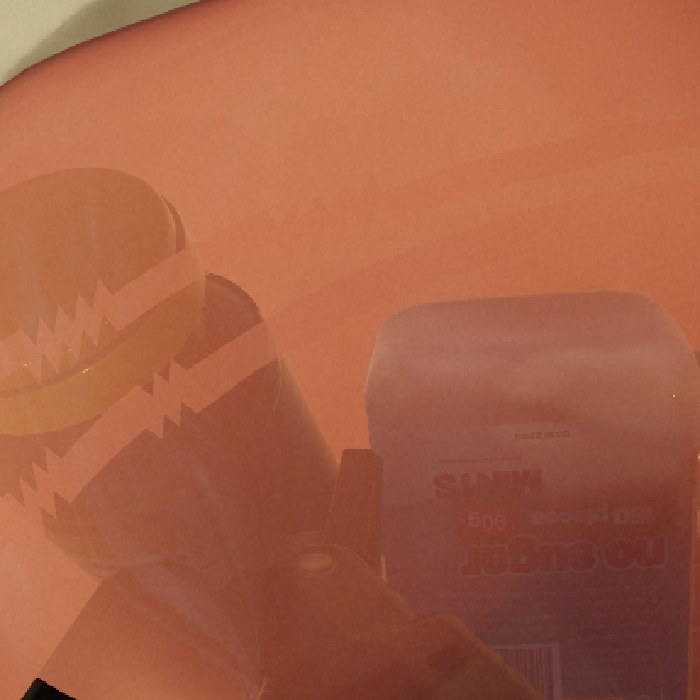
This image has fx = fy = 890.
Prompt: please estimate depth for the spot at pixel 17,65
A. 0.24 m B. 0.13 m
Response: B. 0.13 m

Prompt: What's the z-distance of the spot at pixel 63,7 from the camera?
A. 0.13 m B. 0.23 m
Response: A. 0.13 m

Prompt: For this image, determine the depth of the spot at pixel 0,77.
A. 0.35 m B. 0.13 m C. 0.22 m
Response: B. 0.13 m

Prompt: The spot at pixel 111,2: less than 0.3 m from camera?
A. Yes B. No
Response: A. Yes

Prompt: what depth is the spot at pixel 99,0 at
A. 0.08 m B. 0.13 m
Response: B. 0.13 m

